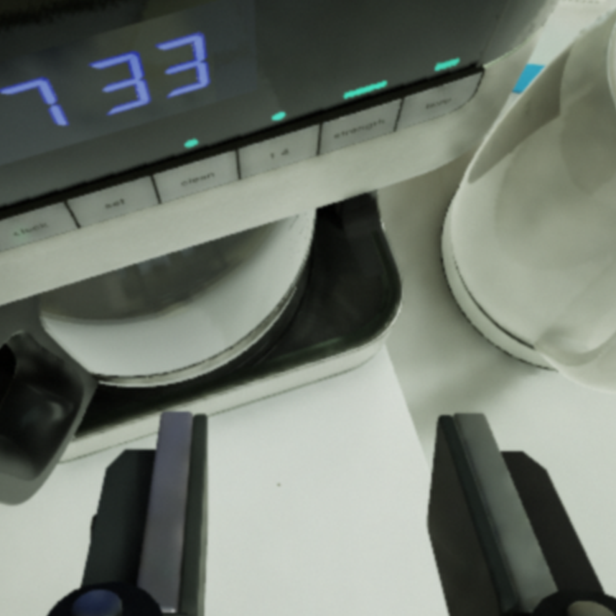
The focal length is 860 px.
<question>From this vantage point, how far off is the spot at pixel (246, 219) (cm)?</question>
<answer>That's 19.2 cm.</answer>
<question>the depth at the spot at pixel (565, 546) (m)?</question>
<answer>Approximately 0.107 m.</answer>
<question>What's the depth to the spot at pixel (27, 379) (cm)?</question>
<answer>Around 33.1 cm.</answer>
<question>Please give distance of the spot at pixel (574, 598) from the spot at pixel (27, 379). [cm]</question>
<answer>Estimated: 27.6 cm.</answer>
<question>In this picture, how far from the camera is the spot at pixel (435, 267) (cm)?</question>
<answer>57.9 cm from the camera.</answer>
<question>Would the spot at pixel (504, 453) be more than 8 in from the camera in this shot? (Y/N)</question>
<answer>N.</answer>
